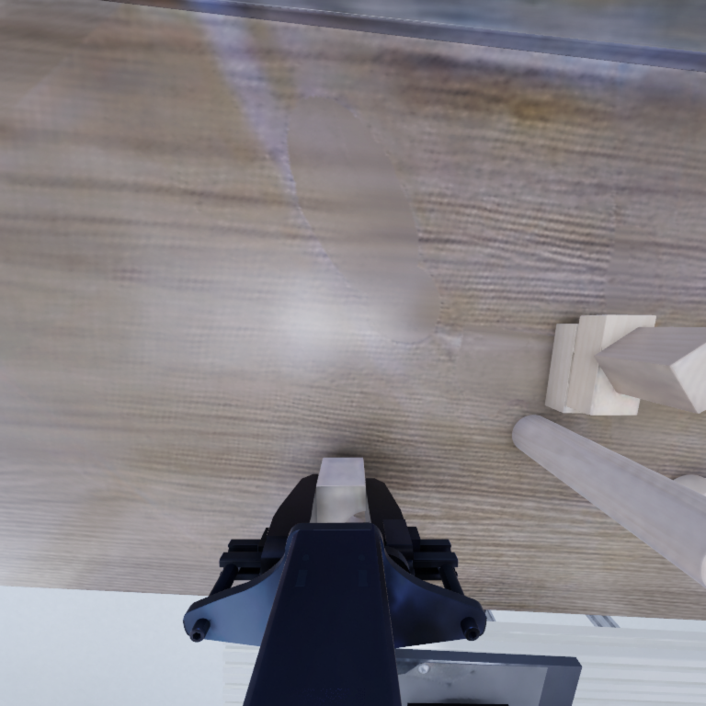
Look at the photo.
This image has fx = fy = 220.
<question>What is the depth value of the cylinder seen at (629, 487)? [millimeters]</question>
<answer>Approximately 98 mm.</answer>
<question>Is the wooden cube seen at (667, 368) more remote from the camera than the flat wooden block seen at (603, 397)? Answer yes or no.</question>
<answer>no</answer>
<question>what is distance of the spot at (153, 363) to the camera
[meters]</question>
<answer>Somewhere near 0.15 m.</answer>
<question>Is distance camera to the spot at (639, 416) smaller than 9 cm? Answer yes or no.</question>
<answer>no</answer>
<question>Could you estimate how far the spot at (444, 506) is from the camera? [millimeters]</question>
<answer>Maybe 173 mm.</answer>
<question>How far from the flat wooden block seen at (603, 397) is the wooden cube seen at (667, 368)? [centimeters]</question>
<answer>Roughly 4 cm in a straight line.</answer>
